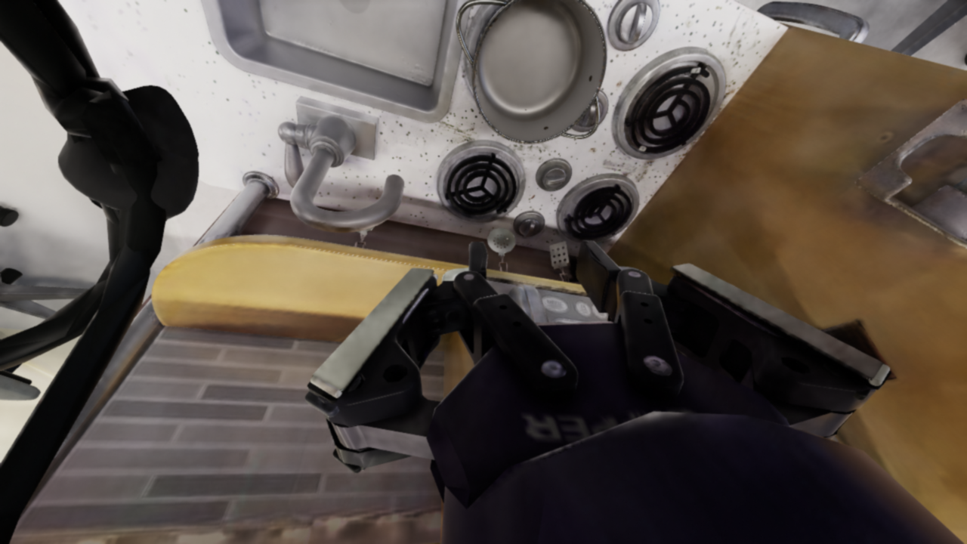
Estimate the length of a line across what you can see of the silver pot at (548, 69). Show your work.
Physical size ≈ 13.1 cm
Edges: (472, 72), (605, 72)
Apparent size = 605 − 472 = 133 px
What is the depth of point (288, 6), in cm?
36.0
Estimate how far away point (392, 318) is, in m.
0.091
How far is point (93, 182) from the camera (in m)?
0.048
